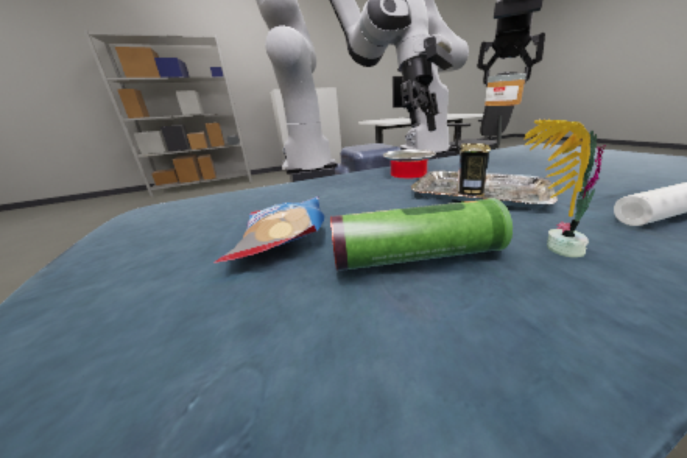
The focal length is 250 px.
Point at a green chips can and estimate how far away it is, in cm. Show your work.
Position in the image: (440, 220)
Edges: (333, 243), (505, 224)
Apparent size = sqrt((505 - 333)^2 + (243 - 224)^2) = 173 px
Real size ≈ 19.6 cm
Depth = focal length * real size / apparent size = 250 * 19.6 / 173 = 28.3 cm
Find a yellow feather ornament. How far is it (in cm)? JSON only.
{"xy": [561, 243], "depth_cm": 31.1}
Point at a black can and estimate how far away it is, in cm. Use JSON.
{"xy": [475, 172], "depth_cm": 48.9}
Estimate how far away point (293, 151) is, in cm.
82.5
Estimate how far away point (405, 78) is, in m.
0.641
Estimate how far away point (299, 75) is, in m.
0.716
